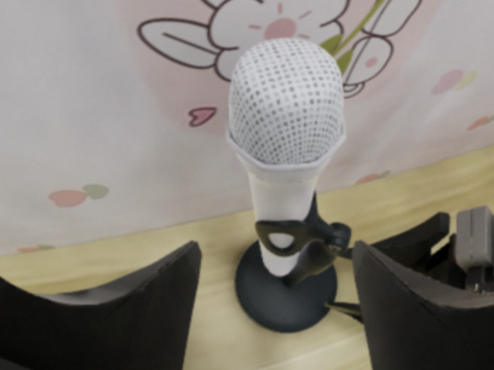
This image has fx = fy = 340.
I want to know the distance between the gripper fingertips and the white microphone located at [300, 113]. (in cm) Digits only.
Answer:
6.0
I want to know the distance between the gripper fingertips and the surface at [256, 71]. (in cm) Digits only.
Answer:
7.0
I want to know the distance between the gripper fingertips and the surface at [7, 275]. (in cm) Digits only.
Answer:
36.7
I want to know the distance between the gripper fingertips and the surface at [239, 321]. (in cm) Digits only.
Answer:
23.7
